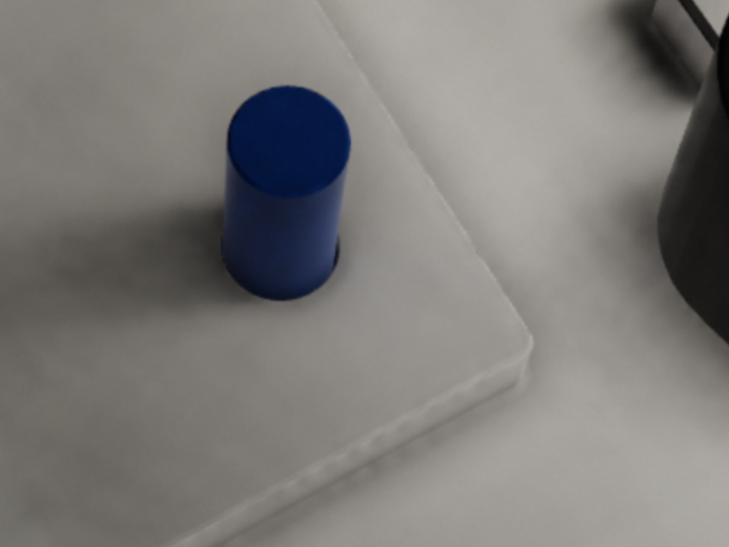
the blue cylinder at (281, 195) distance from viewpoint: 32.1 centimeters
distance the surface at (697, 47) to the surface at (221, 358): 9.0 centimeters
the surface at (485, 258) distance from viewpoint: 37.3 centimeters
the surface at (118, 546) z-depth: 33.9 centimeters
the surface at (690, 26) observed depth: 37.9 centimeters
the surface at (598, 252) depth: 37.5 centimeters
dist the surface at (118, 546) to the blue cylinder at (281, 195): 5.5 centimeters
